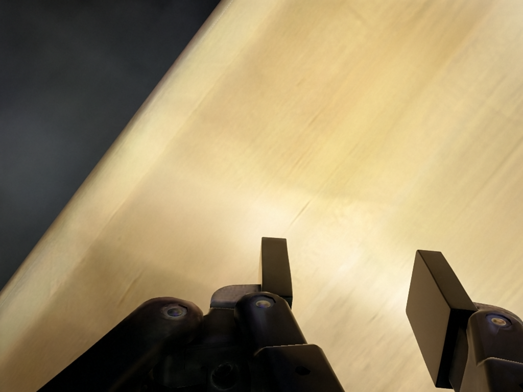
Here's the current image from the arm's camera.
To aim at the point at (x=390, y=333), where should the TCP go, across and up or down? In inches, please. right 1.5, then down 3.2
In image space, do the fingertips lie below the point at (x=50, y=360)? no
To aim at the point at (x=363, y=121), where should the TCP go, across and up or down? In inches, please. right 0.9, then up 0.9
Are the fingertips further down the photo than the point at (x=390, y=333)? no
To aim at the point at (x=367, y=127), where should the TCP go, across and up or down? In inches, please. right 1.0, then up 0.8
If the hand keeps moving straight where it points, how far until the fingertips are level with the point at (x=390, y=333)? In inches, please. 3.9
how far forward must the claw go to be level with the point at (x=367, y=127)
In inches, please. 4.5
